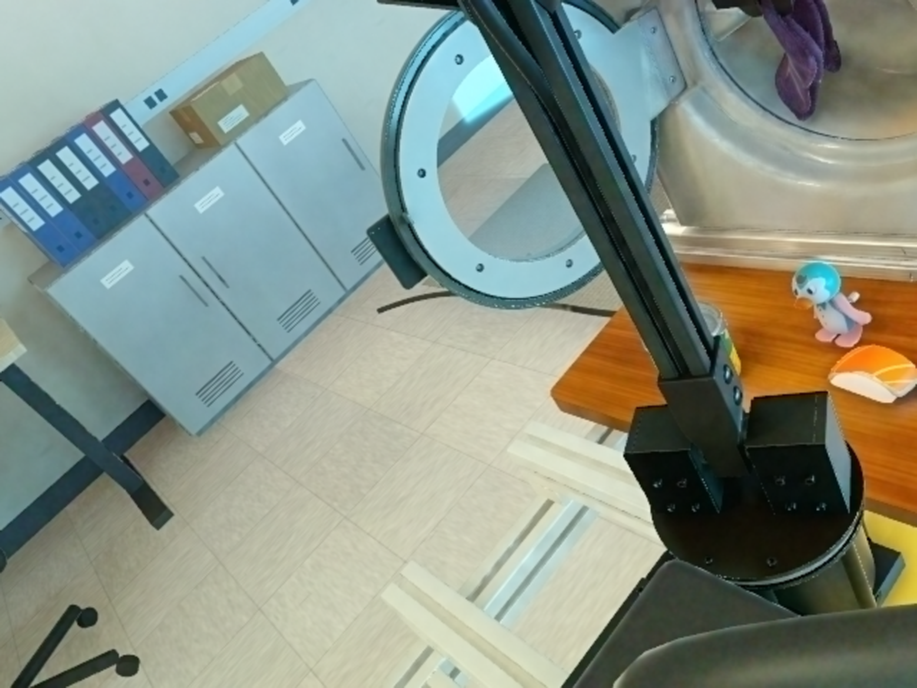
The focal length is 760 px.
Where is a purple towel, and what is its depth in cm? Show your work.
Pixel: (793, 76)
Edge pixels: (780, 61), (839, 50)
Size in pixels = sqrt((839 - 780)^2 + (61 - 50)^2) = 60 px
Real size: about 5.2 cm
Depth = focal length * real size / size in pixels = 760 * 5.2 / 60 = 65.9 cm
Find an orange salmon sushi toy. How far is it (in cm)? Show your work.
Pixel: (877, 369)
Edge pixels: (866, 397), (884, 347)
Size in pixels = sqrt((884 - 866)^2 + (397 - 347)^2) = 53 px
Real size: about 3.8 cm
Depth = focal length * real size / size in pixels = 760 * 3.8 / 53 = 54.5 cm
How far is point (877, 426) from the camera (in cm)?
52.3
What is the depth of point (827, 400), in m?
0.328
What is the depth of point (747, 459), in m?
0.345
